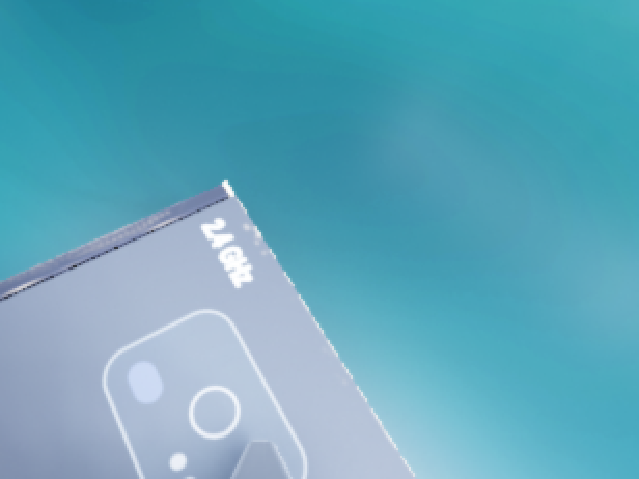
Q: Depth estimate for the spot at pixel (476, 181), please. (Unit: metres) A rough figure will do. Digits only.
A: 0.20
Q: Is it the spot at pixel (293, 372) or the spot at pixel (372, 164) that's closer to the camera?
A: spot at pixel (293, 372)
Q: Find the distance between the spot at pixel (347, 434) and the camera. (Unit: metres) A rough figure will do. Digits only.
A: 0.12
Q: Is the spot at pixel (519, 115) at less than 0.15 m from the camera? Yes or no?
A: no
Q: Give the depth of the spot at pixel (442, 297) relative to the camera. (Unit: metres) A rough figure will do. Digits only.
A: 0.18
Q: what depth is the spot at pixel (552, 467) at
(Unit: metres) A rough figure will do. Digits only.
A: 0.16
Q: how far the spot at pixel (293, 372) from the spot at pixel (372, 164)
(Unit: metres) A rough figure will do. Digits only.
A: 0.10
